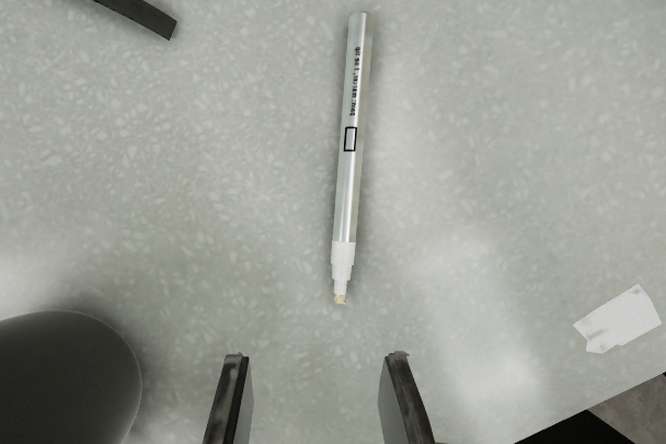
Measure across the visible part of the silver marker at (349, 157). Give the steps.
Physical span ≈ 12.7 cm
Endpoints: (338, 303), (362, 11)
Span in pixels = √((362 - 338)² + (303 - 11)²) = 293 px
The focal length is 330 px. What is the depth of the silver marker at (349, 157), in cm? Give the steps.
Depth = focal length × physical span / span in pixels = 330 × 12.7 / 293 = 14.3 cm
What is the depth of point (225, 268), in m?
0.16
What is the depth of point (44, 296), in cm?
16.1
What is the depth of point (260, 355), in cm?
16.6
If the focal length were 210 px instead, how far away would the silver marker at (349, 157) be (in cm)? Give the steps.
Depth = focal length × physical span / span in pixels = 210 × 12.7 / 293 = 9.1 cm
